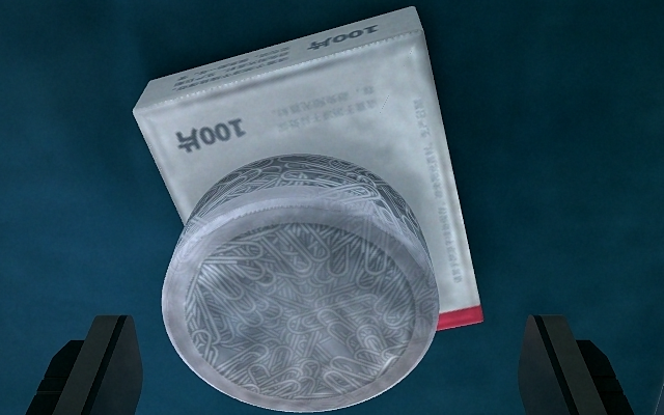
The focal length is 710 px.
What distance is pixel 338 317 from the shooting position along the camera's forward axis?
15.9 cm

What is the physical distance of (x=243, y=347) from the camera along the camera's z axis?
163mm

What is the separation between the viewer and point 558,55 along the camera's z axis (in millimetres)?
169

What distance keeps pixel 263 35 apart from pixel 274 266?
5.5 cm

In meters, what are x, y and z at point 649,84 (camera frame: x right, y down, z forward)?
(0.077, -0.030, 0.172)

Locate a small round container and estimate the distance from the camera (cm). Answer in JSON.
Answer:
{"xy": [353, 172], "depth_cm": 15.7}

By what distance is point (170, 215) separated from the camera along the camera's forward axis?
0.19 metres

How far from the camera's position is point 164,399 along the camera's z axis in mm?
229

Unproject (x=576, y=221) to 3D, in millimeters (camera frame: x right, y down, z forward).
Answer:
(67, 4, 193)

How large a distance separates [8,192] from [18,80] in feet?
0.11

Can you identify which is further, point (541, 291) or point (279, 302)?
point (541, 291)

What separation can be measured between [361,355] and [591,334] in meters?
0.09

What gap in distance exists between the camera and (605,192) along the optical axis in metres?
0.19

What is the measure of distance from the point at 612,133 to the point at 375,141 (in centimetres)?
6.4

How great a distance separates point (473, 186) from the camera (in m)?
0.19

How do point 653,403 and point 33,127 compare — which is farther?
point 653,403

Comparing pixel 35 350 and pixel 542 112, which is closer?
pixel 542 112

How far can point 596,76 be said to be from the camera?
6.74 inches
